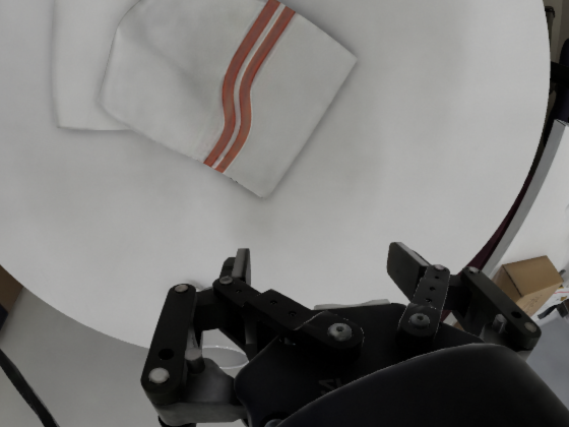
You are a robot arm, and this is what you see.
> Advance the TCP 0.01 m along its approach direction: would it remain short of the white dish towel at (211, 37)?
Yep
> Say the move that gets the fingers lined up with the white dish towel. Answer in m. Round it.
left 0.07 / up 0.14
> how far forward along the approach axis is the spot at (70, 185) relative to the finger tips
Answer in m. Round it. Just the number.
0.11
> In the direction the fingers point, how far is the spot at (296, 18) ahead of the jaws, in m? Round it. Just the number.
0.04
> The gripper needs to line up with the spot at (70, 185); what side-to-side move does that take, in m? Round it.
left 0.26
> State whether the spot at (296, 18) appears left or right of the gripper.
left
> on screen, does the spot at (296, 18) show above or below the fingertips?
Above
